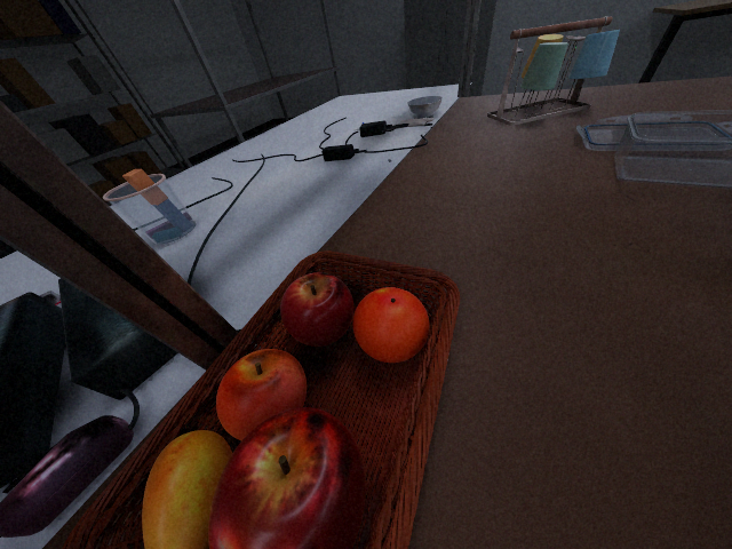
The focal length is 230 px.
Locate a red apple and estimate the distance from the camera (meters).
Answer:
(327, 318), 0.208 meters

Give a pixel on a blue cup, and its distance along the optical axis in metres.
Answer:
(588, 61), 0.559 metres

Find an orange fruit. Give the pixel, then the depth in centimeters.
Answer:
(389, 318), 19.7 centimeters

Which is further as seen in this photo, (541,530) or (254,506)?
(541,530)

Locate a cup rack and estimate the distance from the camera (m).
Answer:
(557,29), 0.565 m

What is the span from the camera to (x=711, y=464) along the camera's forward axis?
6.21 inches

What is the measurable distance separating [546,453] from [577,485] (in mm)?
21

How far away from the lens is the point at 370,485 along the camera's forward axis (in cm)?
17.3

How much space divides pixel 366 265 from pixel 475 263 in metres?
0.15

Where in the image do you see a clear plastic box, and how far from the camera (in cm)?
[708,162], 33.0 cm

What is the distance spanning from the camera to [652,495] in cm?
15.2

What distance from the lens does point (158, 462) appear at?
0.486 ft

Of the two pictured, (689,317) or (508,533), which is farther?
(689,317)

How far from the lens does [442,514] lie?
0.16 m

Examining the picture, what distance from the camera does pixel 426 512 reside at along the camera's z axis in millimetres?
162

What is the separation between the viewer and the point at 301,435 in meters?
0.14

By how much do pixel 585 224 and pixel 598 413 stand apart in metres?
0.27

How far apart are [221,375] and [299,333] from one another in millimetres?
74

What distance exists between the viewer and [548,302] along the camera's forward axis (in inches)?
10.21

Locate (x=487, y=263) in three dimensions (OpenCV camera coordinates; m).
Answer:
(0.163, -0.014, 0.312)

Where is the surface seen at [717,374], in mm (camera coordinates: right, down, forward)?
(288, 82, 191)

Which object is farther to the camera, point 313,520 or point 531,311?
point 531,311
